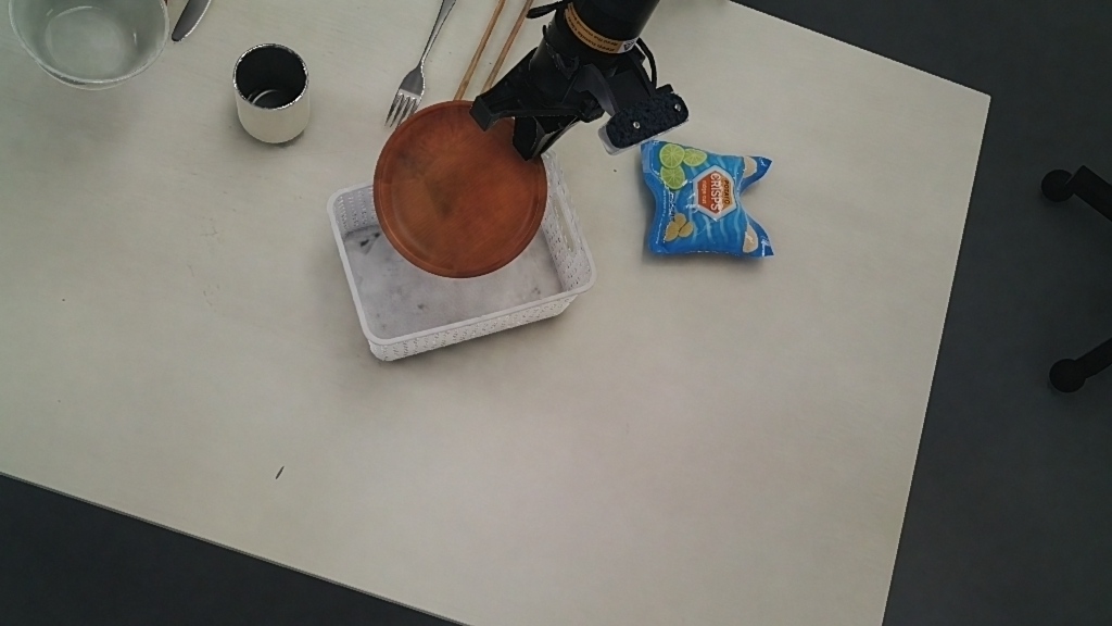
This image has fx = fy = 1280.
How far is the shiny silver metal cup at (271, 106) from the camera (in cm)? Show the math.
Physical size ≈ 9.4 cm
Endpoints: (271, 43), (271, 142)
Size in the image = 142 − 43 = 99 px
Distance = focal length × physical size / size in the image = 1280 × 9.4 / 99 = 121.5 cm
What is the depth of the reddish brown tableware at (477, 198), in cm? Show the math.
Physical size ≈ 14.7 cm
Endpoints: (378, 157), (540, 224)
Size in the image = √((540 − 378)² + (224 − 157)²) = 175 px
Distance = focal length × physical size / size in the image = 1280 × 14.7 / 175 = 107.5 cm
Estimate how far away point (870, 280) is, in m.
1.290
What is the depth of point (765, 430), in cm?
122.4
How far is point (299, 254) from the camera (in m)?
1.199
